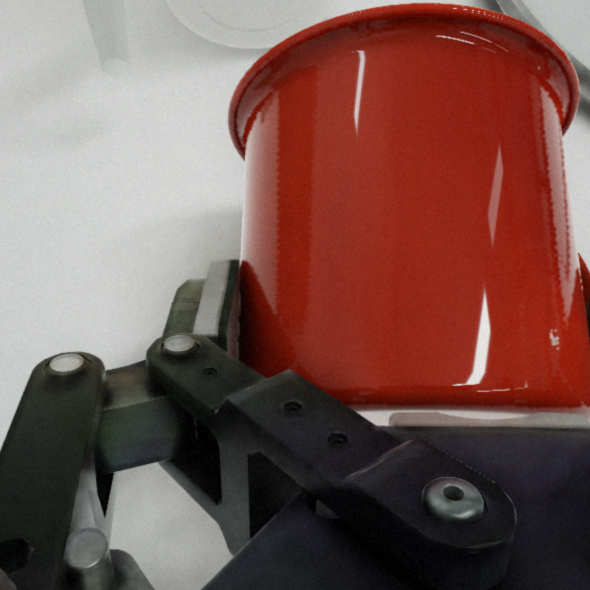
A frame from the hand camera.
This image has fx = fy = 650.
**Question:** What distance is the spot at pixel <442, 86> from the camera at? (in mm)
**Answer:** It's 131 mm away.

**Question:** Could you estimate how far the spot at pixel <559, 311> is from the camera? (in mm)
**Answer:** It's roughly 124 mm from the lens.

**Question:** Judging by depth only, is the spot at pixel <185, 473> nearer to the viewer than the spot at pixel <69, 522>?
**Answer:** no

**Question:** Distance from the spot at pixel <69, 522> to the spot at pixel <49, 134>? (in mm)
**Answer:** Around 174 mm, point to point.

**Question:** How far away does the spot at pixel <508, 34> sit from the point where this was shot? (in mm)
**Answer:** The depth is 137 mm.

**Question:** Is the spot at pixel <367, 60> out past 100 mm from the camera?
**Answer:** yes

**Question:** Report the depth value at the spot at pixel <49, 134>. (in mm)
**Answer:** Somewhere near 222 mm.

